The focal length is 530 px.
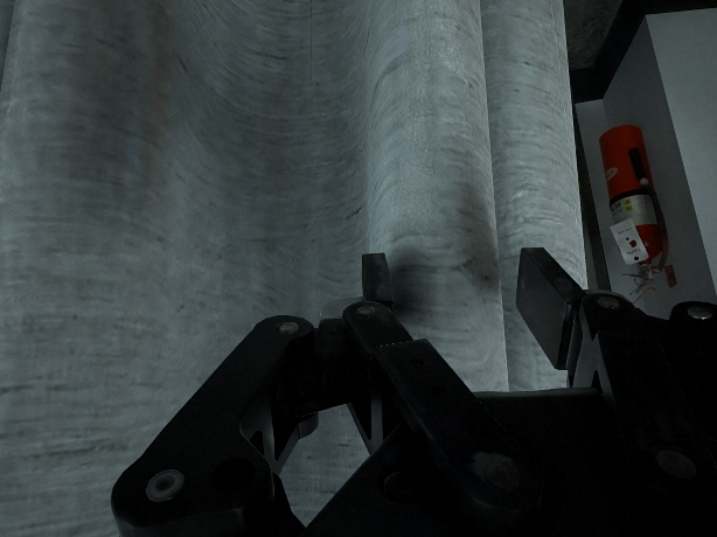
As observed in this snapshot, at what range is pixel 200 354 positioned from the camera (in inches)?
8.72

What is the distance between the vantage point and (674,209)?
1493mm

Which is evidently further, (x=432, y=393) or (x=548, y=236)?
(x=548, y=236)

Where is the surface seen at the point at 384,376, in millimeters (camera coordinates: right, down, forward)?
(5, 20, 99)

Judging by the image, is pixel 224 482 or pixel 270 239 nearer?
pixel 224 482

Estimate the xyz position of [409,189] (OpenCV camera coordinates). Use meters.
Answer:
(0.017, -0.027, 0.182)

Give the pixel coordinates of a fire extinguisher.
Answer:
(637, 189)

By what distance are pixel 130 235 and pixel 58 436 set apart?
0.07m

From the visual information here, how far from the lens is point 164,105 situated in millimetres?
205

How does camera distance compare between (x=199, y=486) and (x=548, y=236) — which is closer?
(x=199, y=486)

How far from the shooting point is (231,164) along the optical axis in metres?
0.26

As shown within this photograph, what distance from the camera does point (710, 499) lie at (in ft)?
0.23

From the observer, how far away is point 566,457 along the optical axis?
0.281ft

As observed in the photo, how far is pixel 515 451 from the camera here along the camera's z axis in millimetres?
78

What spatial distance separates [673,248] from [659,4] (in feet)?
2.45

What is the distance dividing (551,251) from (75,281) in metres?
0.17

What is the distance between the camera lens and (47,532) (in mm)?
139

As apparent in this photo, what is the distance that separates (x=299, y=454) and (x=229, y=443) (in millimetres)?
157
